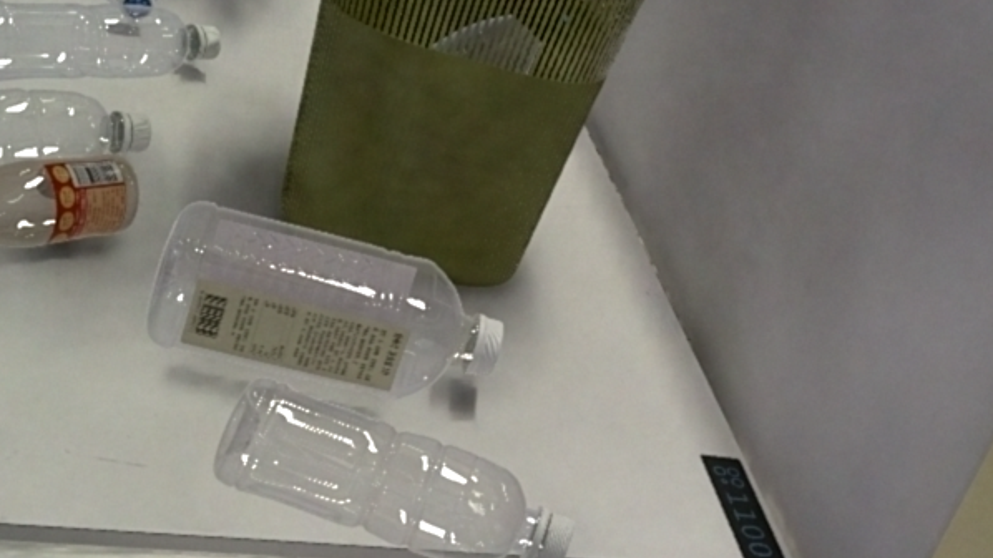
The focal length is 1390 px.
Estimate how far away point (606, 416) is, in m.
1.028
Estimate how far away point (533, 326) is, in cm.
110.1
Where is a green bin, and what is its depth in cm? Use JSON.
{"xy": [470, 185], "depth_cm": 106.7}
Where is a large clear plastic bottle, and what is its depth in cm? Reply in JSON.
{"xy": [372, 331], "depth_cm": 91.5}
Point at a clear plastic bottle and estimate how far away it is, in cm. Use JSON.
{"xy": [377, 484], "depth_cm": 80.3}
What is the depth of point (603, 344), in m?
1.113
